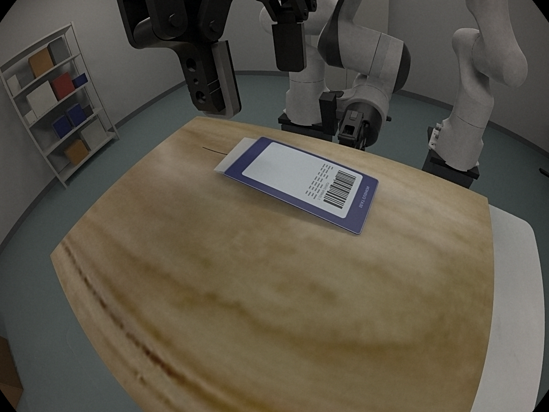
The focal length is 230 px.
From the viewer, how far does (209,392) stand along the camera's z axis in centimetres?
8.3

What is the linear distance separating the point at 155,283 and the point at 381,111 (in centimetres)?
41.3

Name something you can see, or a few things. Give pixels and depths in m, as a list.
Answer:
- product tag [330, 186]: 0.159 m

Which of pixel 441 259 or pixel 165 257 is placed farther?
pixel 165 257

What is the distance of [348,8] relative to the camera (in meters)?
0.281

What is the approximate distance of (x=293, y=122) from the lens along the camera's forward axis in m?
0.697

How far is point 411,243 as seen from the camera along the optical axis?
0.413ft

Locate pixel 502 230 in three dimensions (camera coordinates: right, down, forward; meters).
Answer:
(0.571, 0.062, 0.362)

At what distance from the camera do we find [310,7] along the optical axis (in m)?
0.118

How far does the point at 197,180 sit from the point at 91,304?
0.134m

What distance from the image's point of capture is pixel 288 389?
0.083 metres

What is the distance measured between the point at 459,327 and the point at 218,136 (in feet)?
0.862

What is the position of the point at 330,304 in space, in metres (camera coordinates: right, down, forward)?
(0.030, 0.052, 0.110)

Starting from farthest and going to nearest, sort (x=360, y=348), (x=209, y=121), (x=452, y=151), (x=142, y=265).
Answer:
1. (x=452, y=151)
2. (x=209, y=121)
3. (x=142, y=265)
4. (x=360, y=348)

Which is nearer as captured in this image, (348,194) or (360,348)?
(360,348)

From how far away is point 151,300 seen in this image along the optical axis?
0.119 m

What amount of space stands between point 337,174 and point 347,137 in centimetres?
15.4

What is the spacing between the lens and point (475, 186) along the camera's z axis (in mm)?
1388
